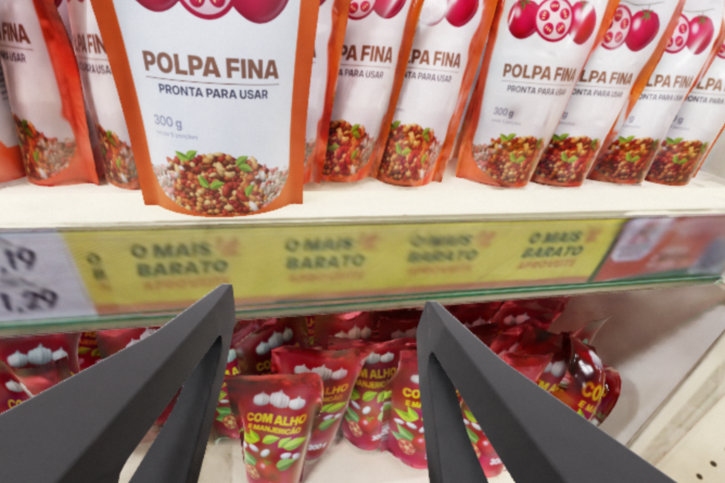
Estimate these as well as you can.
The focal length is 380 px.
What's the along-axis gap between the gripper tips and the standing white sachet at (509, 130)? 0.238 metres
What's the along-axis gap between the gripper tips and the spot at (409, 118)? 0.223 metres
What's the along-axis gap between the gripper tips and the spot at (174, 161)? 0.127 metres
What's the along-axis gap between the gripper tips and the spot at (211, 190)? 0.125 metres
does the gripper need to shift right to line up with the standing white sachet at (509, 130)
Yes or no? yes
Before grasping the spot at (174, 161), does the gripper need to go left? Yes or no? yes
